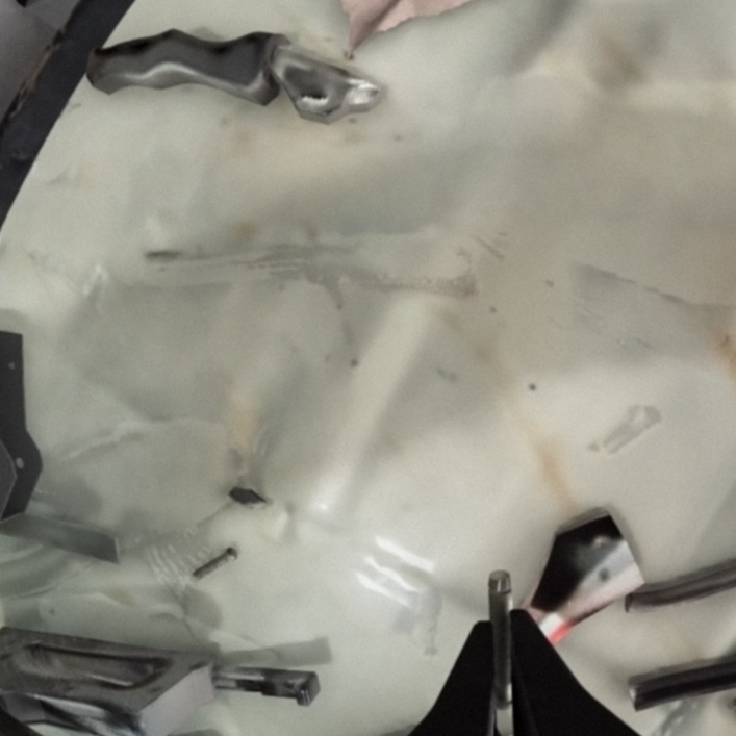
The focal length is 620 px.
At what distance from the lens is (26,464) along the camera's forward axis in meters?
0.294

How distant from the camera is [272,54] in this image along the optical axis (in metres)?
0.246

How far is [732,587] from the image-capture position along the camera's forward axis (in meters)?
0.230

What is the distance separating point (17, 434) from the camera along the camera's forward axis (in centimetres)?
29.4

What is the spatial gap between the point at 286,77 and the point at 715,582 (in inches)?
11.40

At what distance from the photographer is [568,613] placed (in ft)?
0.772

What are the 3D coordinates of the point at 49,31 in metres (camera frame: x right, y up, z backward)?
(-0.261, 0.269, -0.403)

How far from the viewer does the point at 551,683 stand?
0.069 meters

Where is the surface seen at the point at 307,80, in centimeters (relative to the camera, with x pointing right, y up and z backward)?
(-2.9, 12.1, -24.4)

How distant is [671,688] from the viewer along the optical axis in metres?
0.234

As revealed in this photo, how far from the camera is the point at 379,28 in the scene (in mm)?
243

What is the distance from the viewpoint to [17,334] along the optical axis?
0.955 feet

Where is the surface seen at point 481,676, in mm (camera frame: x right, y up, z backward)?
(15, -43, -79)
